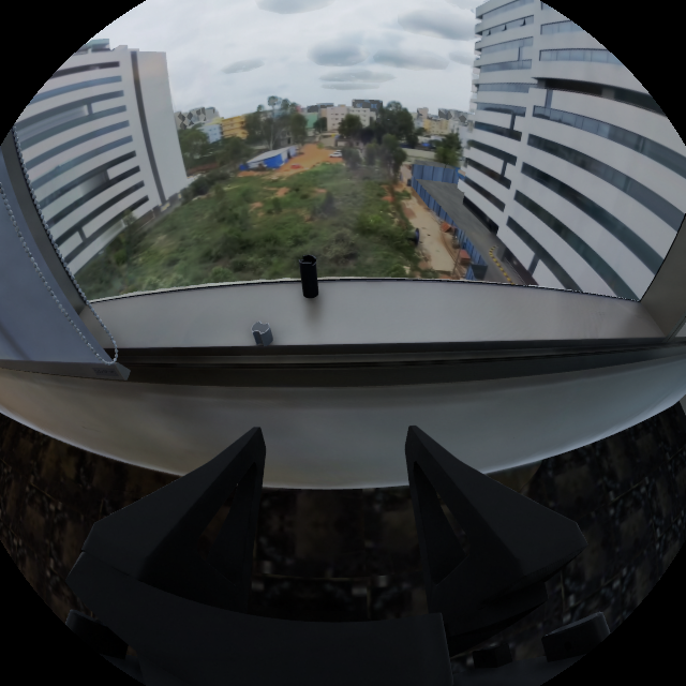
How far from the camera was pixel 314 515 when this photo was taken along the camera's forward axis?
1057mm

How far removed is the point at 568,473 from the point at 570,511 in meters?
0.24

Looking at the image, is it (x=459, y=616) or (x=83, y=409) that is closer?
(x=459, y=616)

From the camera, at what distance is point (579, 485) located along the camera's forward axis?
1000 millimetres

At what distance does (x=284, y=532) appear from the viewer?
996 millimetres

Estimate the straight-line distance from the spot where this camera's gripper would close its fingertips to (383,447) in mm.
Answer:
645

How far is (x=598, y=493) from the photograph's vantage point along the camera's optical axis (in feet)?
3.05

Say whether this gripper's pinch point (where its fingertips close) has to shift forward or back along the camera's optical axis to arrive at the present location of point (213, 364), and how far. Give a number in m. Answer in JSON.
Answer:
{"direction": "forward", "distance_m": 0.235}

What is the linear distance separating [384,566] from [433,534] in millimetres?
1219

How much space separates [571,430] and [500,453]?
1.164ft

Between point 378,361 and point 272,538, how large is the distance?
1.12m

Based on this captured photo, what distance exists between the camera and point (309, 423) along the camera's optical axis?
0.56 m

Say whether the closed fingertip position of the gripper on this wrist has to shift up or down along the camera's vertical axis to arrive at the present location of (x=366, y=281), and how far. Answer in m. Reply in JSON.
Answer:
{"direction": "up", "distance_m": 0.136}

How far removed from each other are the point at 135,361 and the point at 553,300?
73.1 cm

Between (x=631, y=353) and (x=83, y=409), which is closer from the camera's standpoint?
(x=631, y=353)

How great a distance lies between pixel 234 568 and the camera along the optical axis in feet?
0.21

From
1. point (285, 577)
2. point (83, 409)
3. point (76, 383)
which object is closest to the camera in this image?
point (76, 383)

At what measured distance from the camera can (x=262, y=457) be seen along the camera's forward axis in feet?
0.33

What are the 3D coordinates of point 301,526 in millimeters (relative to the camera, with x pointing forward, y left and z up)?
(1017, 184, -821)

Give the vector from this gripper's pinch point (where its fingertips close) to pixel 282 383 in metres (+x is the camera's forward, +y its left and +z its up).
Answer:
(0.292, 0.087, -0.021)

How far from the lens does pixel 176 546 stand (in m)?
0.04

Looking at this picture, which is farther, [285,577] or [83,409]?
[285,577]

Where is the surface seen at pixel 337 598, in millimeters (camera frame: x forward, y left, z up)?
(790, 25, -1078)

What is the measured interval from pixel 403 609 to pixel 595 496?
126.8cm

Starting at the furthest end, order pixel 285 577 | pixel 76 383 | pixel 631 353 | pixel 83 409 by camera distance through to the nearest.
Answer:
1. pixel 285 577
2. pixel 83 409
3. pixel 76 383
4. pixel 631 353

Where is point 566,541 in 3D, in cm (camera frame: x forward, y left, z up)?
(2.9, -4.3, -3.8)

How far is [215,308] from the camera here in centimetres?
38.4
